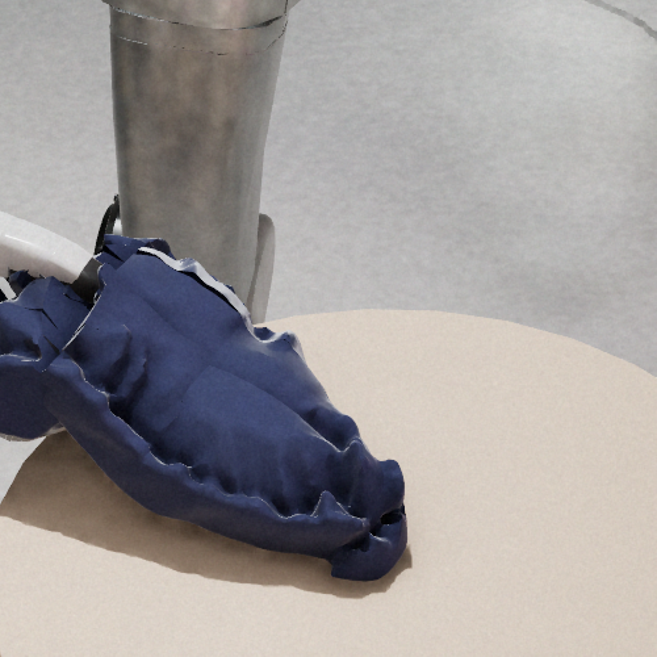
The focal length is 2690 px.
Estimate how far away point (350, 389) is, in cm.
122.3
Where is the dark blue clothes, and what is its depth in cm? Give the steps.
Location: (162, 392)
Endpoints: (141, 505), (238, 298)
Size in pixels = sqrt((238 - 141)^2 + (505 - 298)^2) = 229 px
Real size ≈ 10.0 cm
Depth = focal length * real size / size in pixels = 2690 * 10.0 / 229 = 117.5 cm
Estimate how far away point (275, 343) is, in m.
1.155
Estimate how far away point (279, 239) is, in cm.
212.1
